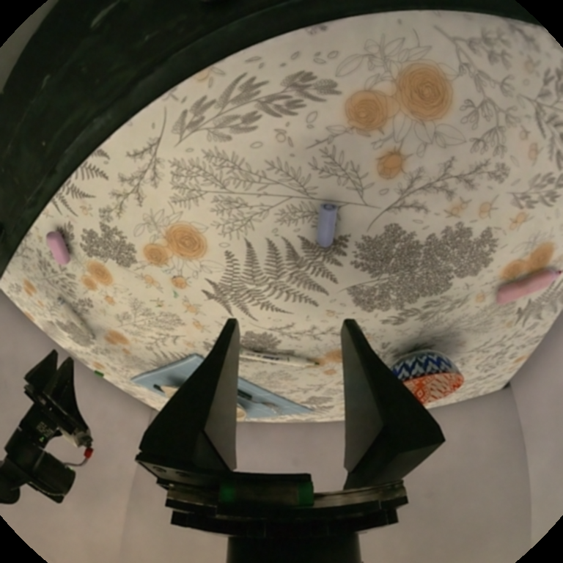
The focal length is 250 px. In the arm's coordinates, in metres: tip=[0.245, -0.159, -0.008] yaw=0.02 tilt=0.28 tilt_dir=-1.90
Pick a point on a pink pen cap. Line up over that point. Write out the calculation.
Pink pen cap: pixel (59, 245)
Spot straight below the gripper: (299, 244)
Offset right in the picture ≈ -0.262 m
Offset up in the picture ≈ 0.003 m
Picture right, in the arm's axes = (cos(yaw), sin(yaw)) = (cos(0.02), sin(0.02)) = (1.000, 0.020)
Picture up, in the arm's axes = (-sin(yaw), cos(yaw)) = (-0.020, 1.000)
Move = offset right * picture right + offset up * picture up = -0.262 * (1.000, 0.020) + 0.003 * (-0.020, 1.000) = (-0.262, -0.002) m
Target = tip + move = (0.245, -0.159) + (-0.262, -0.002) = (-0.017, -0.161) m
Length of the move = sqrt((-0.262)^2 + (-0.002)^2) = 0.262 m
Lined up before the move (within 0.02 m)? 0.262 >= 0.02, so no
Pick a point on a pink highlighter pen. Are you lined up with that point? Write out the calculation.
Pink highlighter pen: pixel (524, 288)
Spot straight below the gripper: (299, 244)
Offset right in the picture ≈ 0.250 m
Offset up in the picture ≈ -0.012 m
Picture right, in the arm's axes = (cos(yaw), sin(yaw)) = (cos(0.02), sin(0.02)) = (1.000, 0.020)
Picture up, in the arm's axes = (-sin(yaw), cos(yaw)) = (-0.020, 1.000)
Move = offset right * picture right + offset up * picture up = 0.250 * (1.000, 0.020) + (-0.012) * (-0.020, 1.000) = (0.250, -0.007) m
Target = tip + move = (0.245, -0.159) + (0.250, -0.007) = (0.495, -0.166) m
Length of the move = sqrt(0.250^2 + (-0.007)^2) = 0.250 m
Lined up (within 0.02 m)? 0.250 >= 0.02, so no
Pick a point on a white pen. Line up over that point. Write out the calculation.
White pen: pixel (254, 353)
Spot straight below the gripper: (299, 244)
Offset right in the picture ≈ -0.047 m
Offset up in the picture ≈ -0.174 m
Picture right, in the arm's axes = (cos(yaw), sin(yaw)) = (cos(0.02), sin(0.02)) = (1.000, 0.020)
Picture up, in the arm's axes = (-sin(yaw), cos(yaw)) = (-0.020, 1.000)
Move = offset right * picture right + offset up * picture up = -0.047 * (1.000, 0.020) + (-0.174) * (-0.020, 1.000) = (-0.044, -0.175) m
Target = tip + move = (0.245, -0.159) + (-0.044, -0.175) = (0.201, -0.334) m
Length of the move = sqrt((-0.044)^2 + (-0.175)^2) = 0.180 m
Lined up before the move (within 0.02 m)? 0.180 >= 0.02, so no
